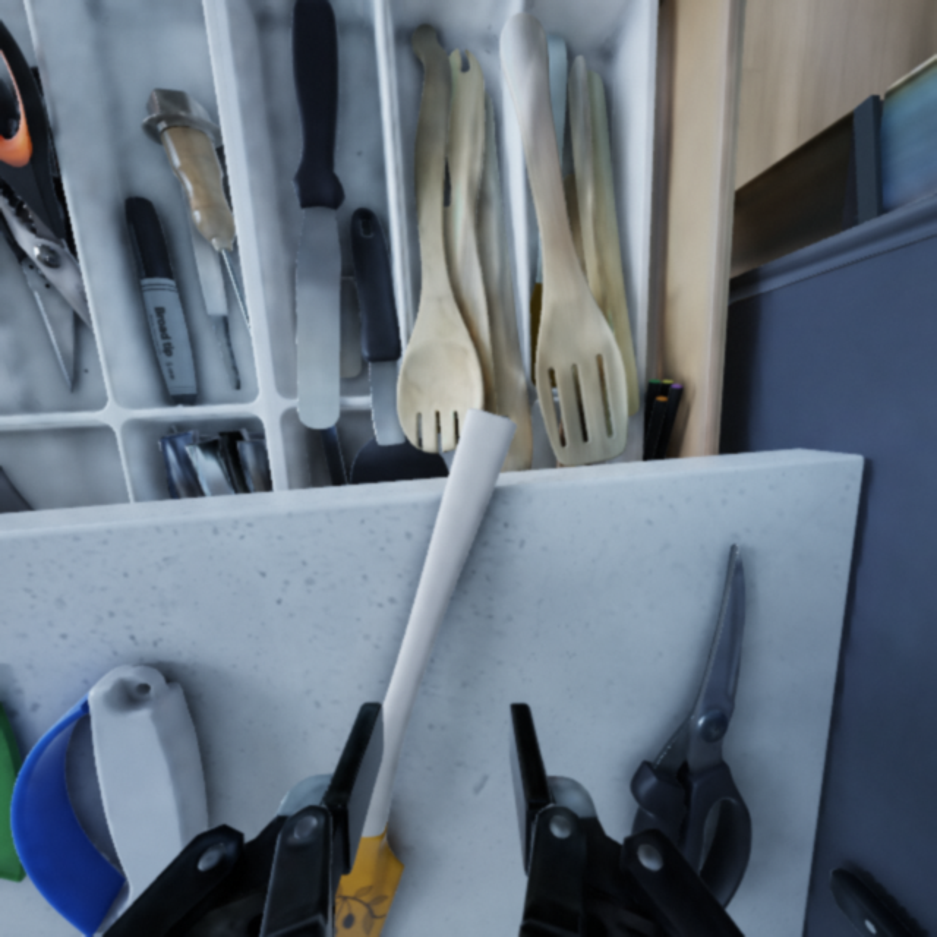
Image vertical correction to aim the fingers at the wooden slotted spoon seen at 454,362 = up
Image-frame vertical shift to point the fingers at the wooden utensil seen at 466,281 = up
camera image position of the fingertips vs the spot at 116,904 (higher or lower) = higher
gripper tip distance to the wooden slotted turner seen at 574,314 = 24.4 cm
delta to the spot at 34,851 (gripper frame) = 16.9 cm left, then 6.3 cm down, then 0.7 cm forward
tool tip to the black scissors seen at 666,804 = 16.1 cm
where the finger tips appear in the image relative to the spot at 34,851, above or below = above
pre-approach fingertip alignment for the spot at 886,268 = 23.9 cm right, then 19.8 cm up
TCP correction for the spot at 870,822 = 25.5 cm right, then 13.0 cm down
